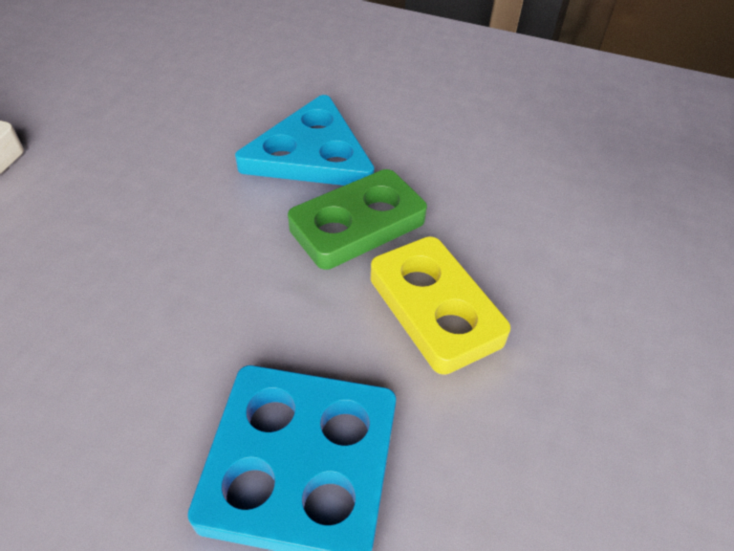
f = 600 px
[request] How much is the width of the yellow rectangle located at x=417, y=313 in inches? Just the number.
[reply] 1.1
[request] Depth-wise, the blue square or the yellow rectangle located at x=417, y=313: which comes first?
[reply] blue square
[request] Sanity check: how long is the green rectangle located at x=366, y=223 really in inches? Just the number.
[reply] 1.8
[request] How long would the yellow rectangle located at x=417, y=313 be if I held it up to a ruler in inches? Just the number.
[reply] 1.8
